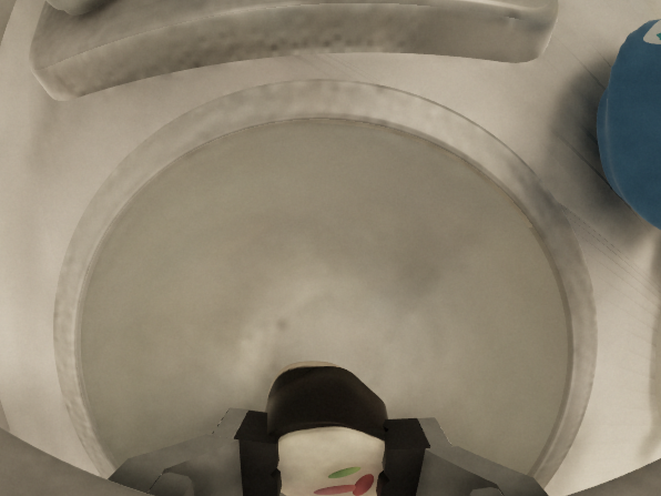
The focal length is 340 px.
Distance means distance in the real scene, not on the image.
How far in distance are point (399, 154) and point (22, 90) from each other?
0.13 m

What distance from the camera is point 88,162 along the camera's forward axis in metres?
0.08

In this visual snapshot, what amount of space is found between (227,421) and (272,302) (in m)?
0.06

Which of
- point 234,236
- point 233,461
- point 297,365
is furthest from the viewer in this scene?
point 234,236

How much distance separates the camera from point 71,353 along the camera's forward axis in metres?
0.07

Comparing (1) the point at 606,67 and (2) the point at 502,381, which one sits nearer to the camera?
(1) the point at 606,67

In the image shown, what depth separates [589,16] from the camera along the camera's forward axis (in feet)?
0.23

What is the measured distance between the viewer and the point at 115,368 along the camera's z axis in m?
0.09

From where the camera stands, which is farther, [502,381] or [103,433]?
[502,381]

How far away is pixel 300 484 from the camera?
6.9cm

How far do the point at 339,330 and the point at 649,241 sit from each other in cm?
11.8

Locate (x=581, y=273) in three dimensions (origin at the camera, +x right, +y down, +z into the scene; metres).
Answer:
(0.065, 0.007, 0.072)

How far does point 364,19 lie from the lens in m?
0.06

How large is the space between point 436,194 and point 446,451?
0.07 metres

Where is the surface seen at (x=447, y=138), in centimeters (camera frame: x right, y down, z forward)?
(2.6, -2.5, 7.2)

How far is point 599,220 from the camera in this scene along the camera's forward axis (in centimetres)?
7.4

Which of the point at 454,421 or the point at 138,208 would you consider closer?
the point at 138,208

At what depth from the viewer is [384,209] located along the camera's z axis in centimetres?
10.8

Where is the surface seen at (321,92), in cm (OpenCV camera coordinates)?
(-0.2, -3.5, 7.2)

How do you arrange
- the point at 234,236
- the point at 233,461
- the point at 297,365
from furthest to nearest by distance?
the point at 234,236, the point at 297,365, the point at 233,461

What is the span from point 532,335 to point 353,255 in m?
0.07

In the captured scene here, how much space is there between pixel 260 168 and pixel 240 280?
1.91 inches

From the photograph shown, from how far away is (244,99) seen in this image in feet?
0.24
